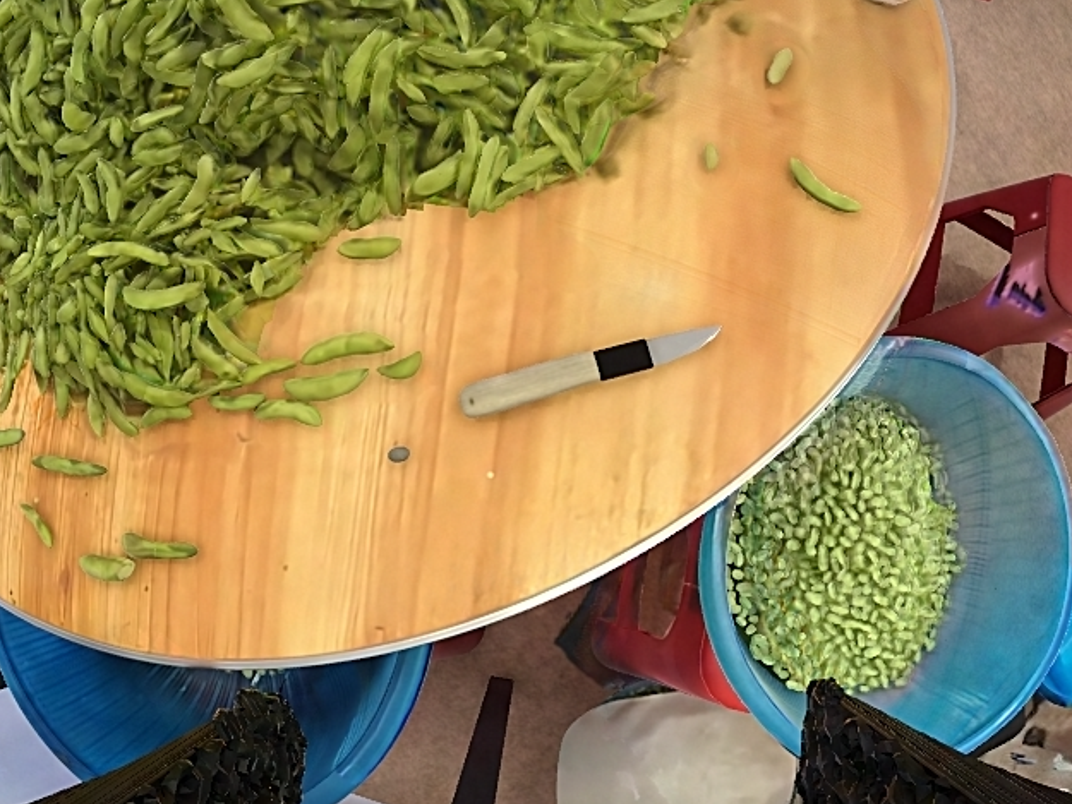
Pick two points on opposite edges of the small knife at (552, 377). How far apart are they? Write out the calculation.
Physical size ≈ 15.7 cm
Endpoints: (461, 404), (720, 330)
Size in the image = √((720 - 461)² + (404 - 330)²) = 269 px
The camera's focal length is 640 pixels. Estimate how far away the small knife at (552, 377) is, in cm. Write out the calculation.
Depth = focal length × physical size / size in the image = 640 × 15.7 / 269 = 37.4 cm
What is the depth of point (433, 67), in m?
0.319
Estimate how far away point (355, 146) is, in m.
0.319
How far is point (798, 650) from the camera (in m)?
0.590
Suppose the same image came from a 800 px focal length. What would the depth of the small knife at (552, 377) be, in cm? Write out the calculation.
Depth = focal length × physical size / size in the image = 800 × 15.7 / 269 = 46.7 cm
